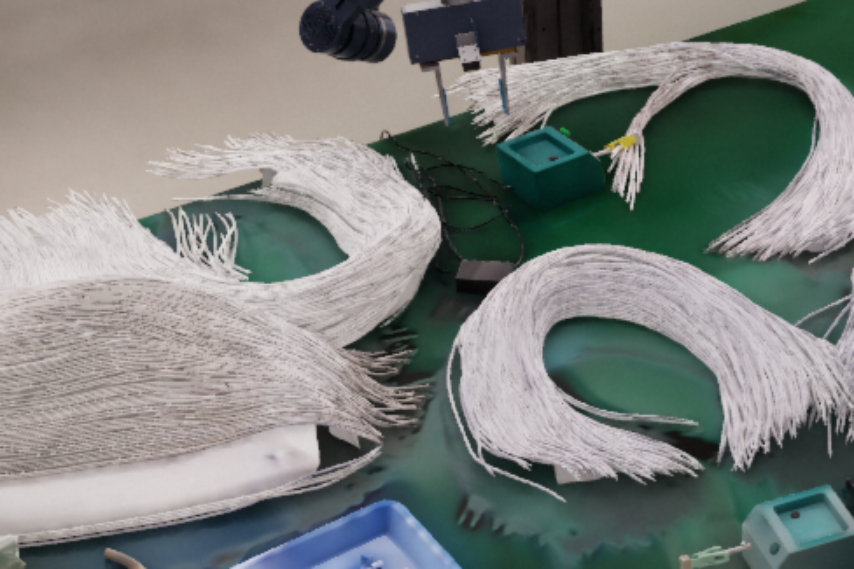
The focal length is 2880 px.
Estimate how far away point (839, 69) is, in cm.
425.0
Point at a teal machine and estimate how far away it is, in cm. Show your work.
Pixel: (560, 181)
Opposite edges: (560, 128), (584, 196)
Size in pixels = sqrt((584 - 560)^2 + (196 - 128)^2) = 72 px
Physical size: about 10.6 cm
Distance from the camera = focal length * physical size / size in pixels = 2880 * 10.6 / 72 = 424.0 cm
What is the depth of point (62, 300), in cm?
364.7
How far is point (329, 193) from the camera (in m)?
3.978
